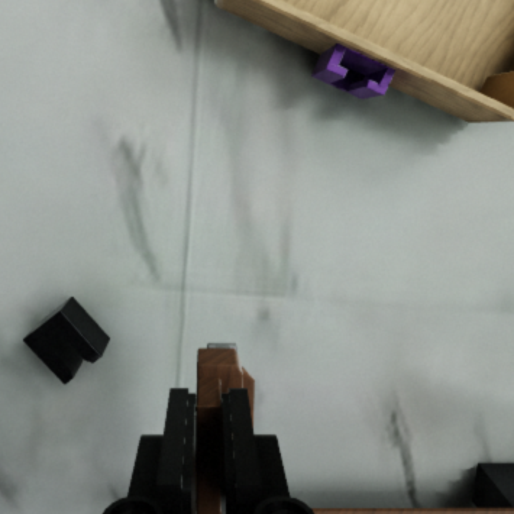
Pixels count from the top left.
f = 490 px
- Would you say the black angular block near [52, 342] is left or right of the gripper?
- Pretty sure it's left.
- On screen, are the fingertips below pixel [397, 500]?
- No.
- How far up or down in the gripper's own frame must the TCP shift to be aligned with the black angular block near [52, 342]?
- Move 1.0 cm down.
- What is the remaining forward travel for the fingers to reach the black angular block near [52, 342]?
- 8.3 cm along the approach axis.
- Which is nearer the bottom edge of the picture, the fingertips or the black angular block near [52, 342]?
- The fingertips are nearer the bottom of the picture than the black angular block near [52, 342].
